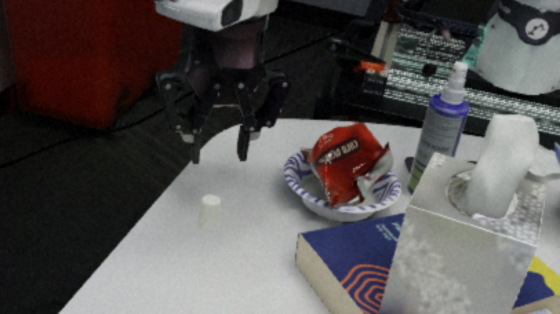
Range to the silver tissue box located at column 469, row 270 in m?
That's 0.620 meters.
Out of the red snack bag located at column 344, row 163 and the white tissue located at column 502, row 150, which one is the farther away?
I think the red snack bag.
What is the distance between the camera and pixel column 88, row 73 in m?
It's roughly 2.241 meters from the lens.
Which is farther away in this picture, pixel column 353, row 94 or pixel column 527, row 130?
Pixel column 353, row 94 sits farther back.
